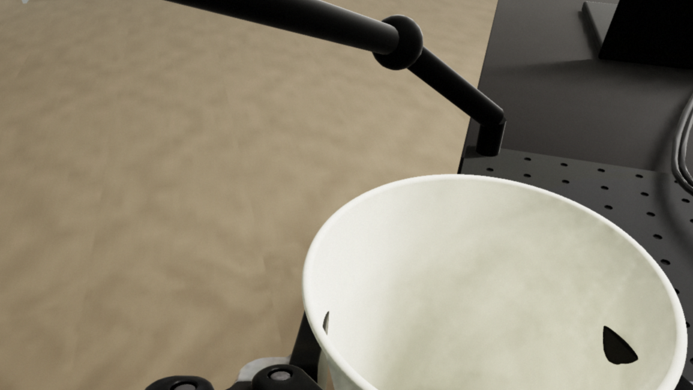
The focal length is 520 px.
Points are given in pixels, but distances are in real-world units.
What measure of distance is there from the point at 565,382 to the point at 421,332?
0.052 metres

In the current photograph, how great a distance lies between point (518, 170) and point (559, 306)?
286 millimetres

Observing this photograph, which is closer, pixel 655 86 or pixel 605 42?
pixel 655 86

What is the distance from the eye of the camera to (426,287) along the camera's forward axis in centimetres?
18.4

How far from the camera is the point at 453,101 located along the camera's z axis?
0.419 m

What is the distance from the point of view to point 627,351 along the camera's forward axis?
134 millimetres

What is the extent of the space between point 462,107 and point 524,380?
277 millimetres

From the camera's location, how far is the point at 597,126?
0.536m

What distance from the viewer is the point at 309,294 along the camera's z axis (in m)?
0.123

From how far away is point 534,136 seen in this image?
1.684 ft

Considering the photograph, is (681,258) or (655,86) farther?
(655,86)

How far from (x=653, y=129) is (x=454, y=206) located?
466 millimetres

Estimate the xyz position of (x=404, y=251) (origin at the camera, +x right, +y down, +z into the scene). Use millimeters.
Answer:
(20, 19, 174)

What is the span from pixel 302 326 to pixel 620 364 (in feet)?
0.283

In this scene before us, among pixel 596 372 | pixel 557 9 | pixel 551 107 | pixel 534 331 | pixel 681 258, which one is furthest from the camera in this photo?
pixel 557 9

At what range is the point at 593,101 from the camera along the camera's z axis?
23.14 inches

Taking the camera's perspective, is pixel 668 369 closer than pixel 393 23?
Yes

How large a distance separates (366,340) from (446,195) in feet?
0.191

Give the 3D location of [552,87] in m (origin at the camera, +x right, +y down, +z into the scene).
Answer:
(0.248, -0.129, 0.617)

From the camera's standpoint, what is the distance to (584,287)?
0.155 metres

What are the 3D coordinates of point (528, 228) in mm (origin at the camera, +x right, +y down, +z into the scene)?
(58, 11, 165)

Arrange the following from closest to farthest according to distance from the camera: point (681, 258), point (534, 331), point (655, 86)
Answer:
1. point (534, 331)
2. point (681, 258)
3. point (655, 86)

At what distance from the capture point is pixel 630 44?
0.673 m
